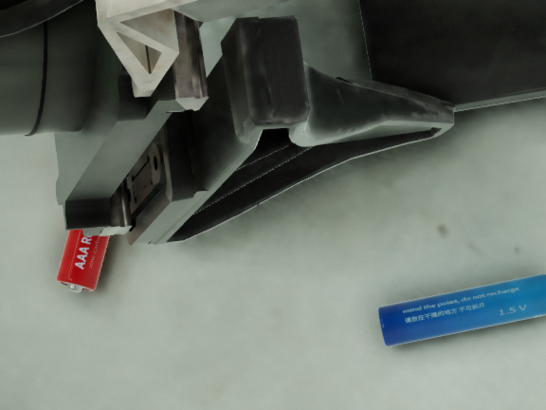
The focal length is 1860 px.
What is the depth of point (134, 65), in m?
0.336
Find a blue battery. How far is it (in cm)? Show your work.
Pixel: (448, 313)
Edges: (464, 289), (472, 330)
Size in the image = sqrt((472 - 464)^2 + (330 - 289)^2) = 42 px
Physical size: about 1.0 cm
Distance from the camera = focal length * physical size / size in the image = 1860 * 1.0 / 42 = 44.3 cm
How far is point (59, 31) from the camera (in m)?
0.372
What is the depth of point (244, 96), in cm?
35.6
